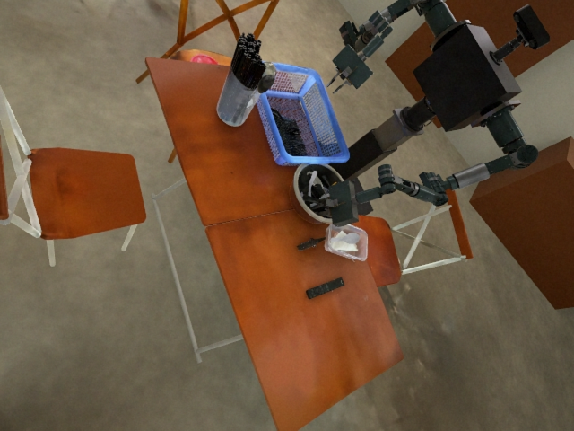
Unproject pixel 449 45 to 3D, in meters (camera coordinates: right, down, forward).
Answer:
(0.655, -0.684, 1.401)

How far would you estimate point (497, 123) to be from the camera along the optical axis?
4.481 feet

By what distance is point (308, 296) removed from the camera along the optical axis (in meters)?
1.242

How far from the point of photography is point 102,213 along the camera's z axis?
131.8 cm

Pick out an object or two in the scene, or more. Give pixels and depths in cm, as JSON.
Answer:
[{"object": "clear container", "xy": [230, 106], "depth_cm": 127.0}, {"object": "black remote control", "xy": [310, 293], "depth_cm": 124.9}, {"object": "chair", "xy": [57, 183], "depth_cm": 127.5}, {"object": "clear plastic box", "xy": [360, 248], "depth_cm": 142.7}, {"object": "blue basket", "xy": [284, 156], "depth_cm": 127.8}]

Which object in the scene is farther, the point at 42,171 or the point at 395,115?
the point at 395,115

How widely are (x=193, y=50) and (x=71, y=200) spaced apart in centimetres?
103.4

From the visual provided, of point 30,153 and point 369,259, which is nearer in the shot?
point 30,153

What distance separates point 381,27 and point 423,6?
36.1 cm

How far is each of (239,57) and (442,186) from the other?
899mm

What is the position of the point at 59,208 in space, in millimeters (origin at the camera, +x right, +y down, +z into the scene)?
(-816, -24, 1248)

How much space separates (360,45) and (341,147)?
1.483 feet

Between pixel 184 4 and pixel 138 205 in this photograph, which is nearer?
pixel 138 205

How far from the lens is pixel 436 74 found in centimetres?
146.8

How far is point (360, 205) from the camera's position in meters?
2.353

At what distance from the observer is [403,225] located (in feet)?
6.725

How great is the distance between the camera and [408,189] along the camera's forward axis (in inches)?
48.61

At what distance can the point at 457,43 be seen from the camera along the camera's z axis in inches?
54.20
